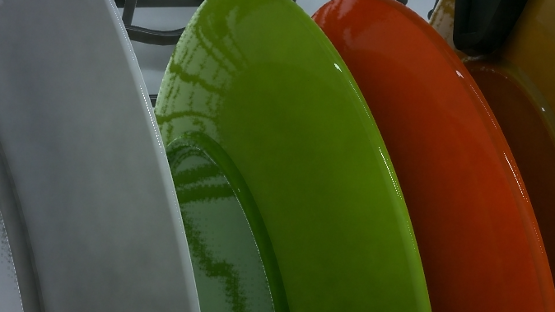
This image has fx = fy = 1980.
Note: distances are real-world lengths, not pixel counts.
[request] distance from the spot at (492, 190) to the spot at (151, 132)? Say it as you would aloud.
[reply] nine centimetres
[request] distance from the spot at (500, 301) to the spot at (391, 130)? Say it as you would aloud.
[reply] five centimetres
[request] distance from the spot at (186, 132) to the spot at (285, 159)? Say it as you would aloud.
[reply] five centimetres
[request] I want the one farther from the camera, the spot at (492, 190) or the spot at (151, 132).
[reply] the spot at (492, 190)
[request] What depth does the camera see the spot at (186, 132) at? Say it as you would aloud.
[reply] forty-five centimetres
